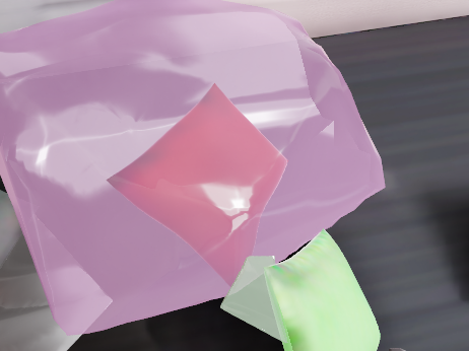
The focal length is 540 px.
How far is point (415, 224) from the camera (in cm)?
22.1
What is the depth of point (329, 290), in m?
0.168
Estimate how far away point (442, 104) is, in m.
0.237
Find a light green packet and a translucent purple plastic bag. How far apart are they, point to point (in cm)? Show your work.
Light green packet: at (333, 302), depth ≈ 16.6 cm
Translucent purple plastic bag: at (181, 144), depth ≈ 17.2 cm
Difference in the image plane ≈ 6.8 cm
Depth difference = 17.2 - 16.6 = 0.6 cm
Straight-line distance = sqrt(difference in the image plane^2 + depth difference^2) = sqrt(6.8^2 + 0.6^2) = 6.8 cm
